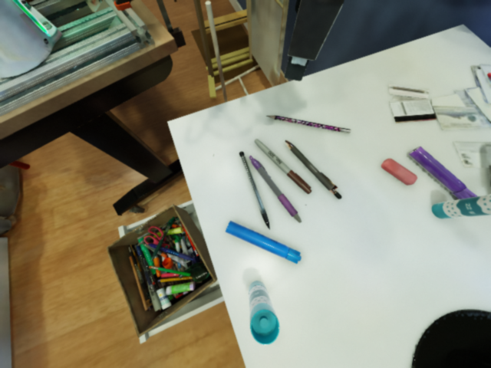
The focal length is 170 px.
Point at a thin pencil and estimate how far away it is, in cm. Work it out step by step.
Location: (331, 127)
Opposite edges: (267, 115), (350, 131)
Apparent size = sqrt((350 - 267)**2 + (131 - 115)**2) = 85 px
True size ~ 16.2 cm
Distance from the camera = focal length * true size / apparent size = 170 * 16.2 / 85 = 32.4 cm
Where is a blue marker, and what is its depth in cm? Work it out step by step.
Location: (249, 237)
Opposite edges: (227, 226), (301, 259)
Apparent size = sqrt((301 - 227)**2 + (259 - 226)**2) = 81 px
True size ~ 11.7 cm
Distance from the camera = focal length * true size / apparent size = 170 * 11.7 / 81 = 24.6 cm
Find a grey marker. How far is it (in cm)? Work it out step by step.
Location: (296, 176)
Opposite edges: (254, 140), (311, 192)
Apparent size = sqrt((311 - 254)**2 + (192 - 140)**2) = 77 px
True size ~ 13.6 cm
Distance from the camera = focal length * true size / apparent size = 170 * 13.6 / 77 = 30.0 cm
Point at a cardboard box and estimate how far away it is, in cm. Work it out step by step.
Location: (147, 323)
Opposite edges: (133, 229), (183, 306)
Apparent size = sqrt((183 - 133)**2 + (306 - 229)**2) = 92 px
True size ~ 24.4 cm
Distance from the camera = focal length * true size / apparent size = 170 * 24.4 / 92 = 45.1 cm
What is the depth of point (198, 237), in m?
0.499
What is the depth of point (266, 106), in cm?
34.5
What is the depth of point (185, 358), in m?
0.809
